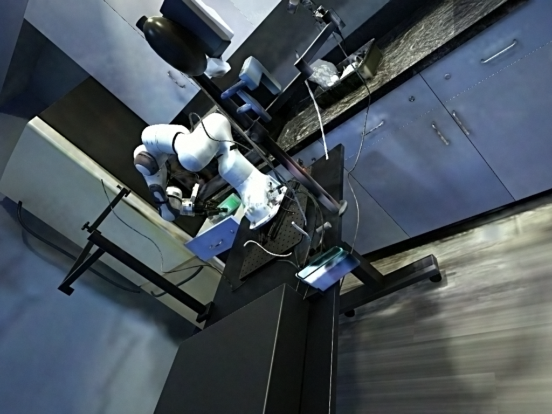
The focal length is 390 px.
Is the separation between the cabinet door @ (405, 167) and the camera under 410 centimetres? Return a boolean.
true
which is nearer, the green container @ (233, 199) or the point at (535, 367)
point at (535, 367)
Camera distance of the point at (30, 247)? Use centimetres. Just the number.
253
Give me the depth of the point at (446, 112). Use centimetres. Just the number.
146
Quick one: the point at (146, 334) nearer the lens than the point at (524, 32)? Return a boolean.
false
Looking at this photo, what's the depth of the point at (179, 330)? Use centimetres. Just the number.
299
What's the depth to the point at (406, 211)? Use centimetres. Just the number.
185
